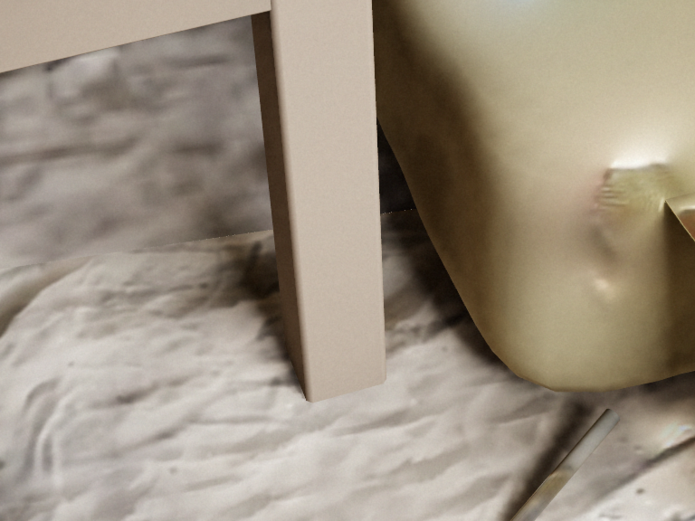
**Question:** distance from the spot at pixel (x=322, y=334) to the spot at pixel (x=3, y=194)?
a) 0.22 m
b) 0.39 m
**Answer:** b)

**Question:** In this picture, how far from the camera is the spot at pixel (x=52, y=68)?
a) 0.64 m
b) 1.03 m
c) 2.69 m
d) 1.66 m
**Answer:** d)

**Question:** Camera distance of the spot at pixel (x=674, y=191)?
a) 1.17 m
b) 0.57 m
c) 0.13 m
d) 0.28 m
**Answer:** a)

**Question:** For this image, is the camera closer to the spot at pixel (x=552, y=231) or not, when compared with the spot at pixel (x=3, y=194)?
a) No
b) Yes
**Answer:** b)

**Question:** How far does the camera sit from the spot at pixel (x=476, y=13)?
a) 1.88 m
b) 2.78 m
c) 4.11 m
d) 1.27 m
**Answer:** d)

